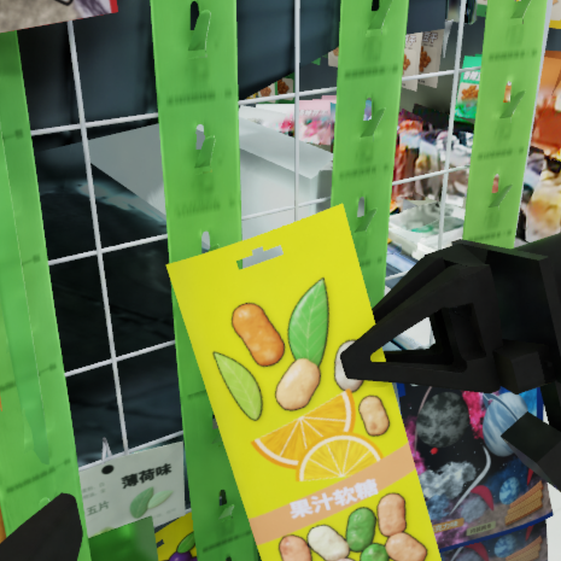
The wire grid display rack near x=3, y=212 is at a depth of 13.0 inches.
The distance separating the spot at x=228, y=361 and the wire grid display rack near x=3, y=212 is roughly 5.3 inches.
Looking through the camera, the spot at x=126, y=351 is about 23.1 inches away.
